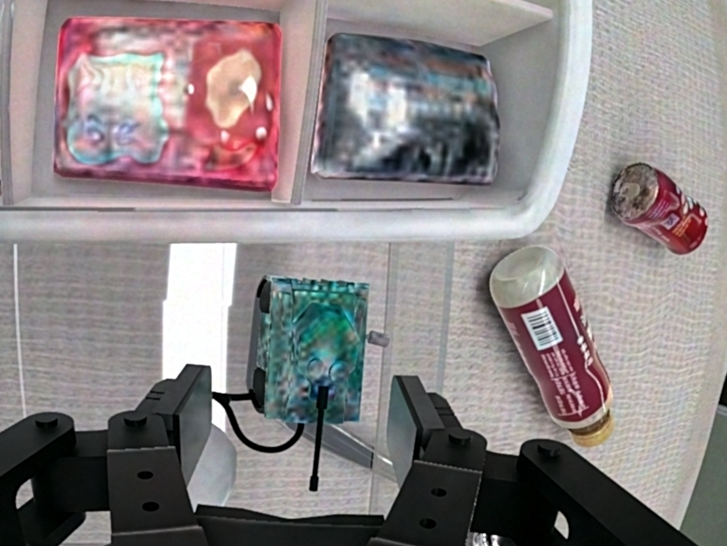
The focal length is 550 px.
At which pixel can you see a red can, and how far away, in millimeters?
(680, 217), 398 millimeters

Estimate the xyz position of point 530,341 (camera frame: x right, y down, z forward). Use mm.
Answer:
(113, 46, 358)

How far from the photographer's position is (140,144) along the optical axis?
10.6 cm

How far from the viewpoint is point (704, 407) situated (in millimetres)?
537

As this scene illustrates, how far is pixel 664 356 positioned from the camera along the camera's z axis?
485 millimetres

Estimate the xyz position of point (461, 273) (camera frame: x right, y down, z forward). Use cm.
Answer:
(6.8, 0.1, 37.5)

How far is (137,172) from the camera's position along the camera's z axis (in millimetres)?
108

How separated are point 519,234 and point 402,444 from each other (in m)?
0.059

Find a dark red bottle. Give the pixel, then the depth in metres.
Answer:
(558, 314), 0.345 metres

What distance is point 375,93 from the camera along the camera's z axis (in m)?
0.122

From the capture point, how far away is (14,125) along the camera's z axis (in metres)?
0.085

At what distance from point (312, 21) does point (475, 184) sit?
62 mm

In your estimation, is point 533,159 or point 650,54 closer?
point 533,159

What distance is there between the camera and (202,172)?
11.1 centimetres

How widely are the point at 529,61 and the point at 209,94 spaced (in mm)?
77

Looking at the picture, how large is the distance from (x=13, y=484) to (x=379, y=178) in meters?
0.103

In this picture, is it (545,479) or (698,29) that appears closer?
(545,479)

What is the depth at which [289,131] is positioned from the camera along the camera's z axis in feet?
0.366

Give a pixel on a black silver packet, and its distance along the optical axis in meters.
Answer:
(427, 126), 0.128 meters

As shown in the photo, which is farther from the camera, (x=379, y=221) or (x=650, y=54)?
(x=650, y=54)
